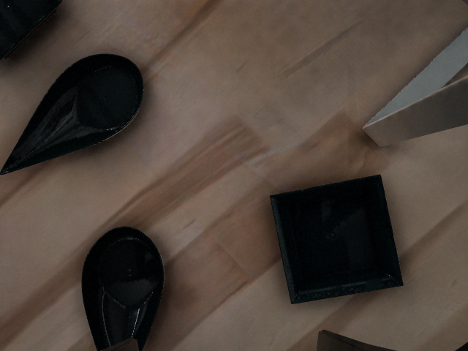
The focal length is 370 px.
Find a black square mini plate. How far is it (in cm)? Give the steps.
Position in the image: (345, 232)
Edges: (280, 251), (392, 229)
Apparent span = sqrt((392 - 280)**2 + (251 - 229)**2) = 114 px
Actual span ~ 6.2 cm
Distance = focal length * actual span / apparent span = 370 * 6.2 / 114 = 20.1 cm
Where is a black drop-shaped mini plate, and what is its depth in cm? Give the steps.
Position in the image: (61, 129)
Edges: (54, 82), (81, 149)
Apparent span = sqrt((81 - 54)**2 + (149 - 82)**2) = 72 px
Actual span ~ 4.4 cm
Distance = focal length * actual span / apparent span = 370 * 4.4 / 72 = 22.6 cm
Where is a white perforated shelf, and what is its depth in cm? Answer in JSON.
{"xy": [418, 116], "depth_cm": 14.6}
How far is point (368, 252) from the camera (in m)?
0.217
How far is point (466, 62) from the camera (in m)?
0.213
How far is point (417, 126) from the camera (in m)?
0.153
